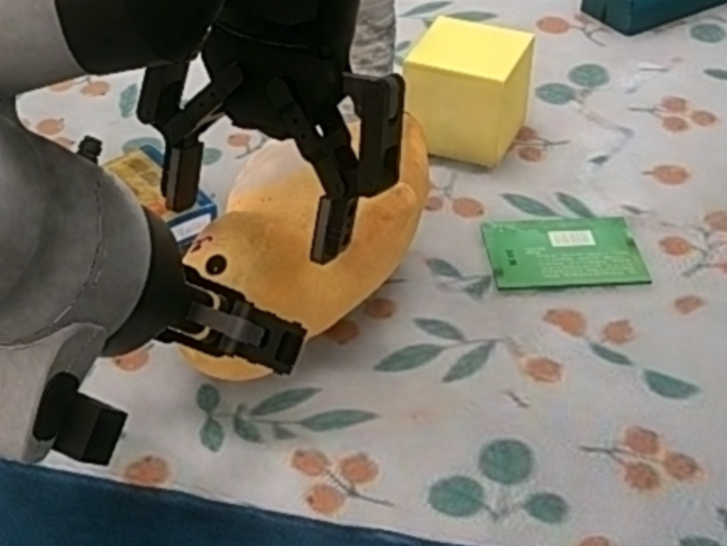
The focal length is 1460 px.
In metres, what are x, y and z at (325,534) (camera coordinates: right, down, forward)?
(-0.020, 0.133, 0.744)

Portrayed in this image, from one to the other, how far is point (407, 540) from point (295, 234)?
0.584 feet

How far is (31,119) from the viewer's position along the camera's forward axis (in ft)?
3.446

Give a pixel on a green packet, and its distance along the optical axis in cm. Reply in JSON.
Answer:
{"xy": [540, 256], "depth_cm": 93.0}

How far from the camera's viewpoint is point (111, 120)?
105.3 centimetres

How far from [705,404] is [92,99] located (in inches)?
19.80

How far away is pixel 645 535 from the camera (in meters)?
0.747

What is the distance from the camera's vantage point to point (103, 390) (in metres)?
0.823

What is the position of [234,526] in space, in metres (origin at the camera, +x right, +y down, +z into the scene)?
(-0.066, 0.130, 0.746)

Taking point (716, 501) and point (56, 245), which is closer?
point (56, 245)

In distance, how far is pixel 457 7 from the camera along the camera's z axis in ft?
3.950

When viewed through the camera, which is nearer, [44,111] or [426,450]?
[426,450]

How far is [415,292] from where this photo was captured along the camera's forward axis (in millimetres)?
903

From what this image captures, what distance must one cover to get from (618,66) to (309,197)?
1.320 feet

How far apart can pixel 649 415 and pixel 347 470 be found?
0.173 m

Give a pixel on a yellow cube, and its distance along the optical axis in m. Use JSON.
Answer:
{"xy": [465, 119], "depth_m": 1.001}

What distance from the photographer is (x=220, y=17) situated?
724 mm

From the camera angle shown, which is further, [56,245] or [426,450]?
[426,450]

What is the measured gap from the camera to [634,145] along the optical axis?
1.043 meters
